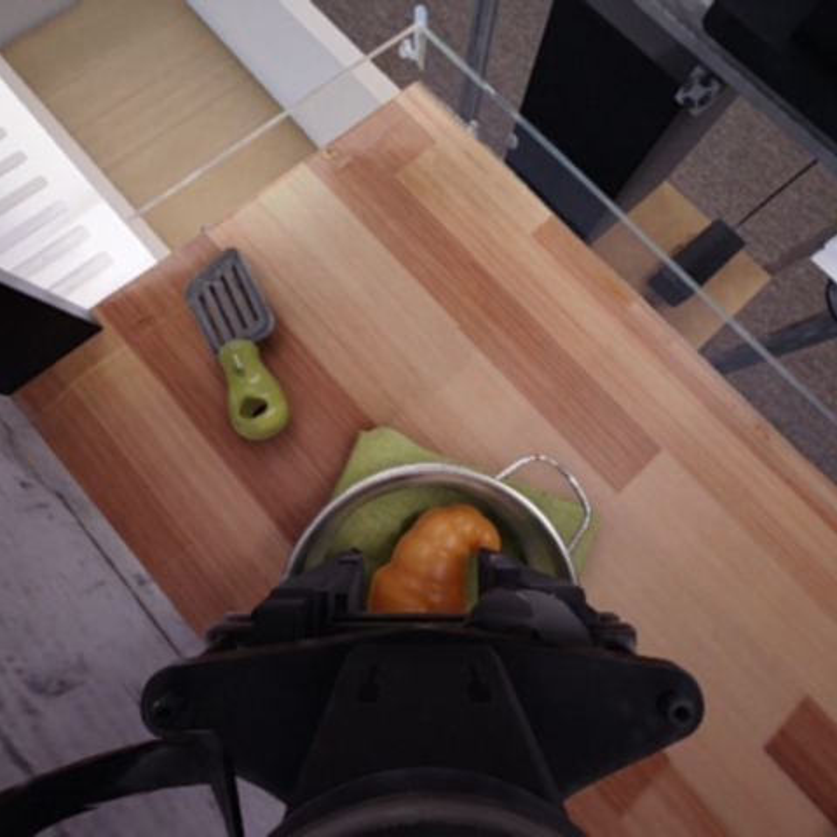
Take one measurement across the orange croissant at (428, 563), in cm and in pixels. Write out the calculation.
Real size: about 2.7 cm
Endpoints: (396, 545), (465, 583)
Apparent size = sqrt((465 - 396)^2 + (583 - 545)^2) = 79 px
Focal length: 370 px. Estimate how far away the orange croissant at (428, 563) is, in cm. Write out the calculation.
Depth = focal length * real size / apparent size = 370 * 2.7 / 79 = 12.6 cm
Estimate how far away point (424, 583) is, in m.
0.122
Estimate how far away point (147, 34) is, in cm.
30.5
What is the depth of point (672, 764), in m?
0.144
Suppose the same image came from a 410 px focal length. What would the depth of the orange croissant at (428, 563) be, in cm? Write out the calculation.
Depth = focal length * real size / apparent size = 410 * 2.7 / 79 = 14.0 cm
